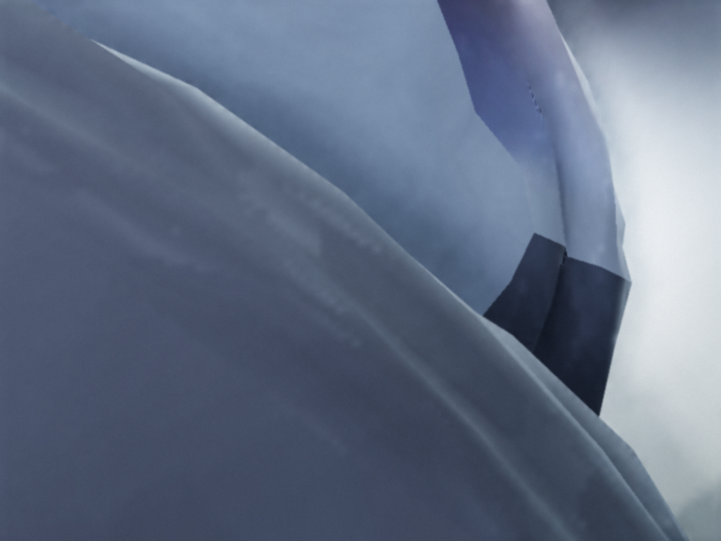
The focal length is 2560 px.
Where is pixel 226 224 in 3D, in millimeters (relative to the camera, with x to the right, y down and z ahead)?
(-21, -7, 395)

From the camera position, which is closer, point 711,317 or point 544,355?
point 544,355

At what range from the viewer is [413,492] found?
370 millimetres

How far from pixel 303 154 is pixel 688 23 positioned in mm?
152

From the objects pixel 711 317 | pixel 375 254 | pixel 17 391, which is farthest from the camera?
pixel 711 317

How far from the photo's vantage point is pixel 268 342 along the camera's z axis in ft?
1.23

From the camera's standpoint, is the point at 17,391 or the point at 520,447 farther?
the point at 520,447

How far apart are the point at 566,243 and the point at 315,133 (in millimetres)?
64

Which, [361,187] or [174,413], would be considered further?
[361,187]

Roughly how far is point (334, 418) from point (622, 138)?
287mm

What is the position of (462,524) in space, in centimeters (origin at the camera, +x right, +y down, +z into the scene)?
(1.5, 3.7, 36.9)

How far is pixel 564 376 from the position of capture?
561 mm

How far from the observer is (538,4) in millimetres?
578

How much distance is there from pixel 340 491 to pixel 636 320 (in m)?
0.28

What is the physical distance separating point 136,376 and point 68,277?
0.02 m

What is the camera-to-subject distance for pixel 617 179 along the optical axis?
0.64 meters

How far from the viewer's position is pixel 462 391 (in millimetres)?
410

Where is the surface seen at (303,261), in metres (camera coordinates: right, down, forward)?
(-0.009, -0.001, 0.400)

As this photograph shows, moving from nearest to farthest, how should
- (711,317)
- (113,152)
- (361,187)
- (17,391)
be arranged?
1. (17,391)
2. (113,152)
3. (361,187)
4. (711,317)

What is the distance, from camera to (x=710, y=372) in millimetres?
632

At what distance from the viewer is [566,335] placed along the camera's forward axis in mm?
561

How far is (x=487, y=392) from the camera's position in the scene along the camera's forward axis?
1.359ft

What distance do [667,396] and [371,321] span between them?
24.7cm
